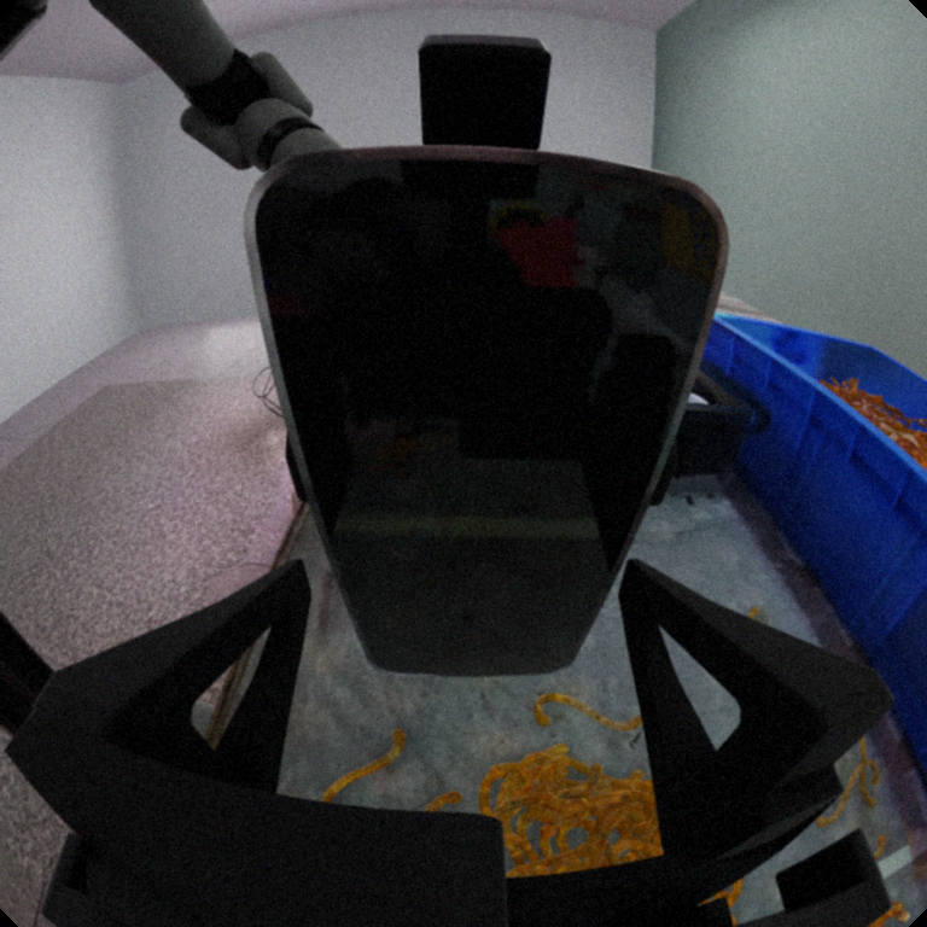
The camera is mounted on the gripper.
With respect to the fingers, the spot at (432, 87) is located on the left.
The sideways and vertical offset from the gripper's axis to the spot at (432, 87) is 1.0 centimeters left and 14.0 centimeters up.
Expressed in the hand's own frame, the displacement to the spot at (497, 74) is 1.0 centimeters right, 14.4 centimeters up and 5.5 centimeters forward.
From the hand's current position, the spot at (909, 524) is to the right.
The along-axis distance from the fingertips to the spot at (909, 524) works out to 6.8 centimeters.
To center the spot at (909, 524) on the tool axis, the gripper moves 32.0 centimeters right and 4.9 centimeters down.
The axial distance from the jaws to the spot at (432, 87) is 5.8 centimeters.
